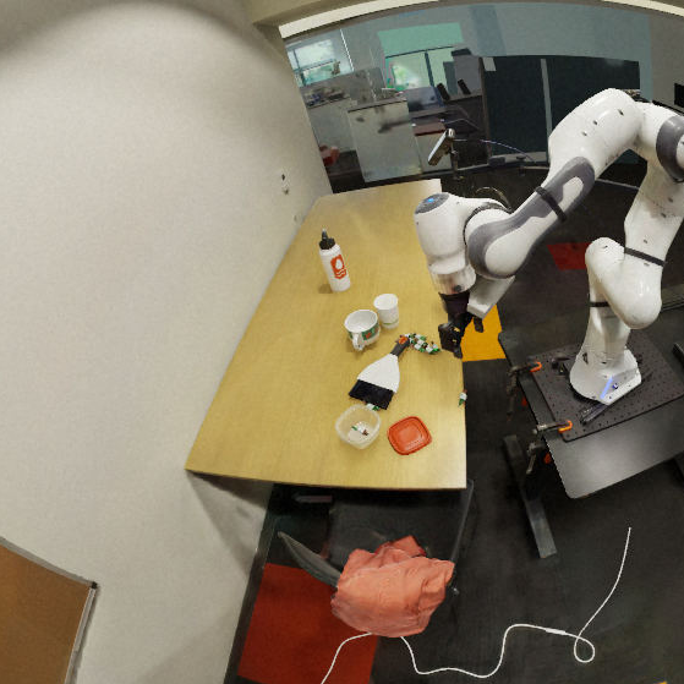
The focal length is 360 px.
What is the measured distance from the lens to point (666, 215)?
453mm

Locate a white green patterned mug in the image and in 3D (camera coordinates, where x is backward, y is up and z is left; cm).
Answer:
(357, 324), at (-135.7, 6.4, -5.9)

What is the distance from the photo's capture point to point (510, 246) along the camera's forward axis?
489 mm

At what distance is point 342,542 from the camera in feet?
3.507

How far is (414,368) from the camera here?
117.4 cm

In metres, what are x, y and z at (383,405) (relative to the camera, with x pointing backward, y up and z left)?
(-1.079, -0.192, -0.125)

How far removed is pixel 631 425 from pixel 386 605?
0.761m

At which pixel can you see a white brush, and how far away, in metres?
(377, 381), 1.138 metres

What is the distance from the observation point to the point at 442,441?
0.959 metres

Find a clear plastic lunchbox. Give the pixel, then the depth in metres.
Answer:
[360,414], 1.058 metres

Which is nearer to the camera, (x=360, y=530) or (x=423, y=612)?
(x=423, y=612)

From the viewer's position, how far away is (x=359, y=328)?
1361mm

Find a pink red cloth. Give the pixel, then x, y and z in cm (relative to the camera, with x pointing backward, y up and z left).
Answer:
[404,598], at (-61.2, -52.8, -12.5)

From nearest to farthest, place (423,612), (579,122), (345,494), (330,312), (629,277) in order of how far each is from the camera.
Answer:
(579,122), (629,277), (423,612), (345,494), (330,312)

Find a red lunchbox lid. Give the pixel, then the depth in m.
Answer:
(404,438), 0.991 m

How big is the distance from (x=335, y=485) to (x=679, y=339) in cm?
121.1

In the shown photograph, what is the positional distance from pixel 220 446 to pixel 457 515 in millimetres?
804

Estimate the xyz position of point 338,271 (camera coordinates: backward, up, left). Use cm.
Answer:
(-152.1, 30.0, 1.6)

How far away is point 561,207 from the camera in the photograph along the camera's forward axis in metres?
0.452

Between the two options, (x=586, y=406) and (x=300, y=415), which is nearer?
(x=586, y=406)

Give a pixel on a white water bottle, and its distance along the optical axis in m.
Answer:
(339, 271), 1.524 m

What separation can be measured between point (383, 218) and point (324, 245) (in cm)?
74.3

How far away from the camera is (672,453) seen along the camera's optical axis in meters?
0.628
